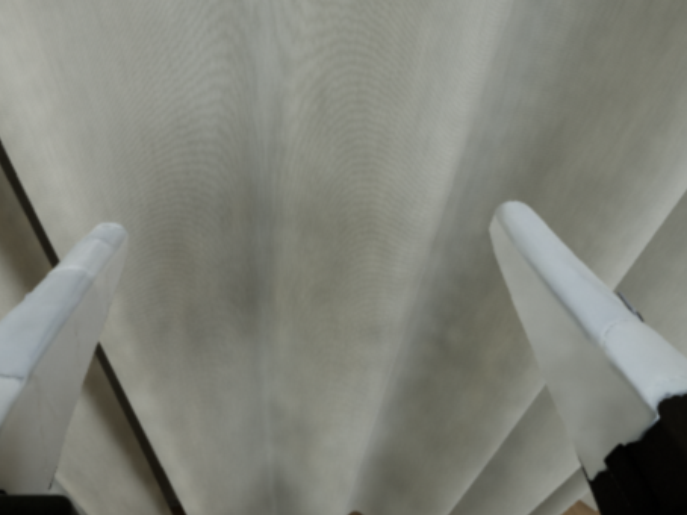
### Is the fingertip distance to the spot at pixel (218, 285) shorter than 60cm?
yes

